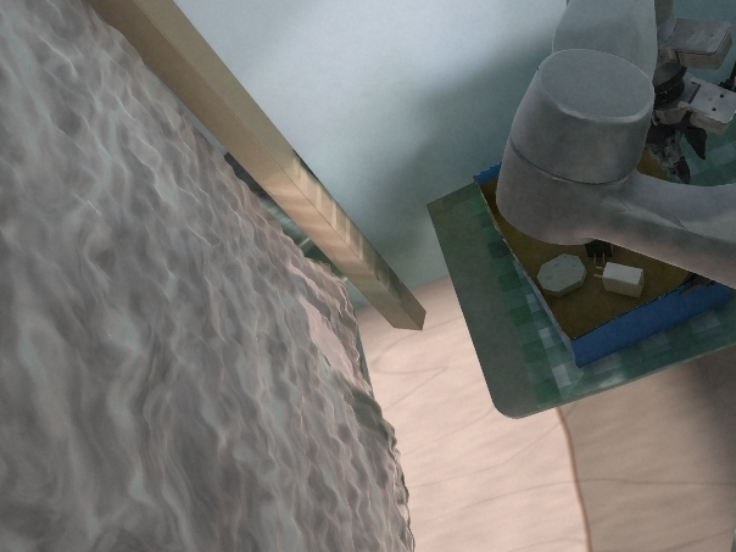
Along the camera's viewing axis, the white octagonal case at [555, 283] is 115.4 cm out.
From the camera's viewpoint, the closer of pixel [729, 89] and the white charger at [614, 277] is pixel [729, 89].
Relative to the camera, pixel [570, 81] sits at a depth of 52.0 cm.
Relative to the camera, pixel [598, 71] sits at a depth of 53.5 cm.
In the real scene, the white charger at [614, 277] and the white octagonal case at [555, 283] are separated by 9.2 cm, point to point.
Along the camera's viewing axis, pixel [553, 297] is 116.7 cm out.
